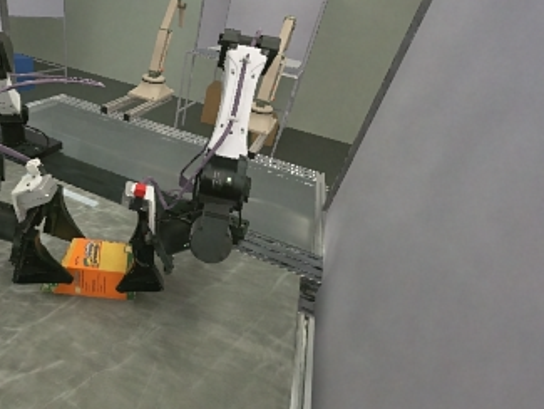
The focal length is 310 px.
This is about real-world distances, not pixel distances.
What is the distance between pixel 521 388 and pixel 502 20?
0.358 m

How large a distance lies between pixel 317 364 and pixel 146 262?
32.2cm

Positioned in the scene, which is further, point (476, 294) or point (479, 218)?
point (479, 218)

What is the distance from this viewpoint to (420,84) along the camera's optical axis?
1.932 feet

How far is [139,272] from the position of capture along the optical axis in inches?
18.50

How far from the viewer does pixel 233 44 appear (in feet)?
1.545

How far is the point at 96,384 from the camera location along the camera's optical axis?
0.390m

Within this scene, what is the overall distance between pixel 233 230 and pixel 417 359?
457 millimetres

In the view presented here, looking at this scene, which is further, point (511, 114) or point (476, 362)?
point (511, 114)

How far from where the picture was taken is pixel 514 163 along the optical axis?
0.306 meters

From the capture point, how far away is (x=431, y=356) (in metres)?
0.315

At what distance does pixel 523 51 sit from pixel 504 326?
0.245 meters

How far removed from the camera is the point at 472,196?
0.341 meters

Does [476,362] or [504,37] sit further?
[504,37]

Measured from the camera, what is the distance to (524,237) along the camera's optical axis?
271mm

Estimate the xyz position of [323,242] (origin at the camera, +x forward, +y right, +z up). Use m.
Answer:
(0.860, 0.091, -0.085)

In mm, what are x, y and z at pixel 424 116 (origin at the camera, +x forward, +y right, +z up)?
(521, 191, 131)
